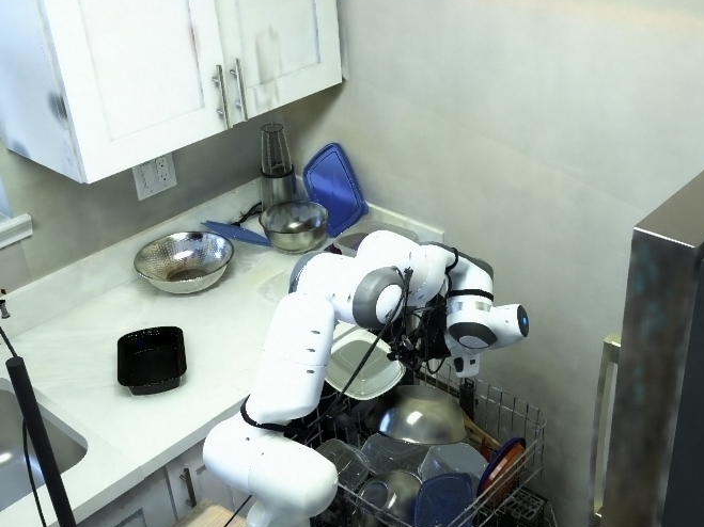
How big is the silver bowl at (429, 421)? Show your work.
True span ≈ 23.5 cm
Edges: (373, 410), (463, 419)
Span in pixels = √((463 - 373)² + (419 - 410)²) = 90 px
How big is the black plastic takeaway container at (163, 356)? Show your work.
True span ≈ 15.5 cm
Edges: (117, 364), (185, 357)
Span in pixels = √((185 - 117)² + (364 - 357)²) = 68 px
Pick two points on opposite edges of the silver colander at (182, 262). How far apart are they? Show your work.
True span ≈ 25.2 cm
Edges: (133, 262), (228, 262)
Span in pixels = 228 - 133 = 95 px
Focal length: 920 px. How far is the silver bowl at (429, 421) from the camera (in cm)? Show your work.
Distance from the camera = focal length × true span / span in pixels = 920 × 23.5 / 90 = 240.2 cm
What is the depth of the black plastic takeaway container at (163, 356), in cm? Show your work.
Distance from the camera = focal length × true span / span in pixels = 920 × 15.5 / 68 = 209.7 cm
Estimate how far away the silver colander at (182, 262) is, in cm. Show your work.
Distance from the camera = focal length × true span / span in pixels = 920 × 25.2 / 95 = 244.0 cm
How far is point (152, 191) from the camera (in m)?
2.489
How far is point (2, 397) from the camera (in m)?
2.203
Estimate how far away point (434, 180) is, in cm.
239.8
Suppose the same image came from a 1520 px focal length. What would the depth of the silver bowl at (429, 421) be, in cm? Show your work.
Distance from the camera = focal length × true span / span in pixels = 1520 × 23.5 / 90 = 396.9 cm
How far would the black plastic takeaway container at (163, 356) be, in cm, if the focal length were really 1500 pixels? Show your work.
Distance from the camera = focal length × true span / span in pixels = 1500 × 15.5 / 68 = 341.9 cm
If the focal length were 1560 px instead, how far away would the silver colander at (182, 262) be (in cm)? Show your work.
Distance from the camera = focal length × true span / span in pixels = 1560 × 25.2 / 95 = 413.8 cm
